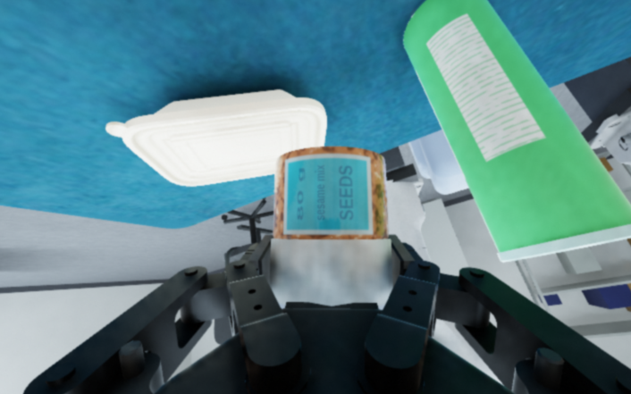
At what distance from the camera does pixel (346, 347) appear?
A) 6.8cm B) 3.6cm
A) 6.8cm
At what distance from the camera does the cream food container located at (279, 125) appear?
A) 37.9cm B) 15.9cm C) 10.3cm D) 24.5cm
D) 24.5cm
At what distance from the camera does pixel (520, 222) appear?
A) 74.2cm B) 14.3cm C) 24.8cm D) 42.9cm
B) 14.3cm
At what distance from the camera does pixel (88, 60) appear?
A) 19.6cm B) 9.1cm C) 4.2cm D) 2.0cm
A) 19.6cm
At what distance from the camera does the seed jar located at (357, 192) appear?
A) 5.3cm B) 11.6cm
B) 11.6cm
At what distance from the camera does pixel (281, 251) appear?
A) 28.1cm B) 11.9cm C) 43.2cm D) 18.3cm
B) 11.9cm
